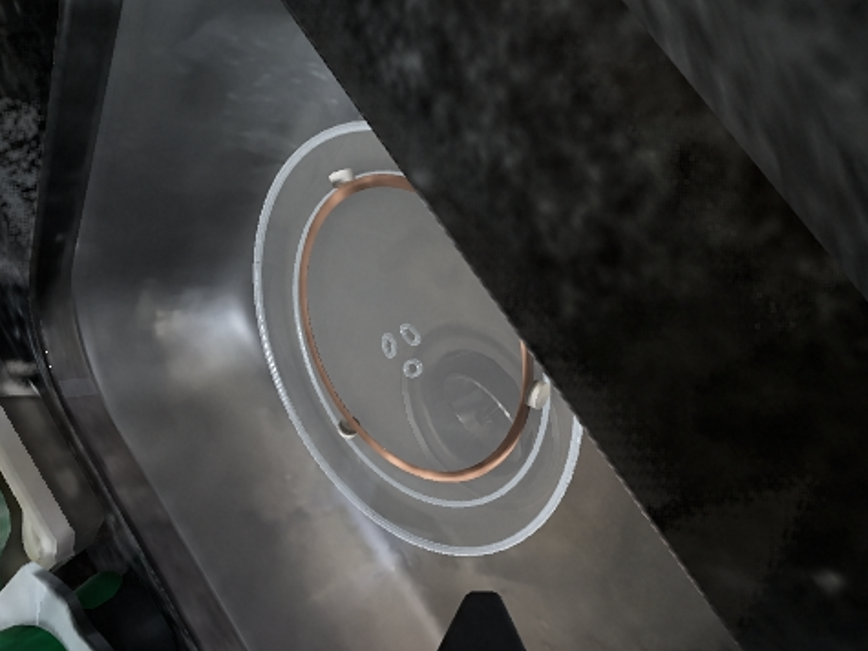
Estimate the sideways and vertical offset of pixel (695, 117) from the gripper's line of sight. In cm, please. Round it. 4 cm to the right; 8 cm up
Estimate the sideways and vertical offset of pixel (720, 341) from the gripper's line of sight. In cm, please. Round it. 5 cm to the right; 4 cm up
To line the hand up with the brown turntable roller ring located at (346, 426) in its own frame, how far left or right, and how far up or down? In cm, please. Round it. 9 cm to the left; 11 cm down
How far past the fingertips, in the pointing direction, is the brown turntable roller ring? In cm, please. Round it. 27 cm
